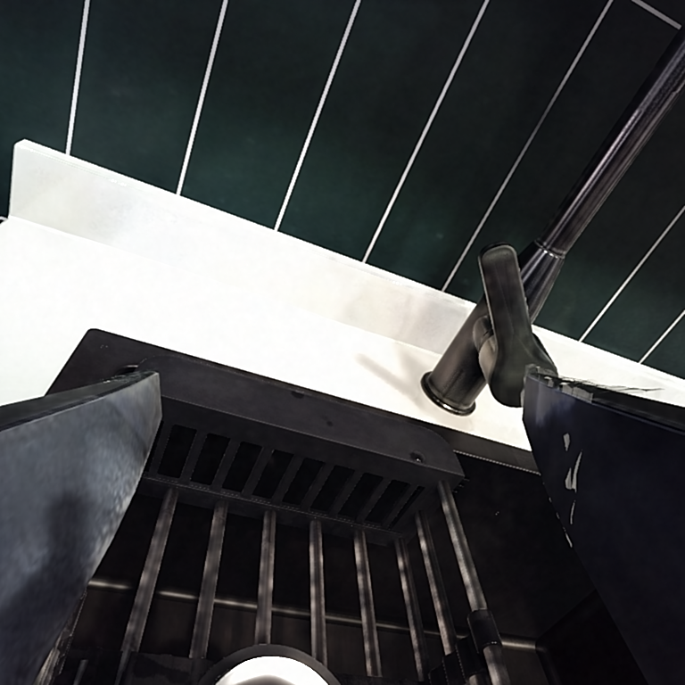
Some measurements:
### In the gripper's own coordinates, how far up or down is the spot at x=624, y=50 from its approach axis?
up by 128 mm

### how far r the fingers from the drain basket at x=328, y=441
202 mm

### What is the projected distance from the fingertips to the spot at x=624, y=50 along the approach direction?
300 mm

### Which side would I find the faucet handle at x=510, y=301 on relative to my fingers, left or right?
right

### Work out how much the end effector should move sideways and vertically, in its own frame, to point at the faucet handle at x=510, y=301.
right by 95 mm, down by 23 mm

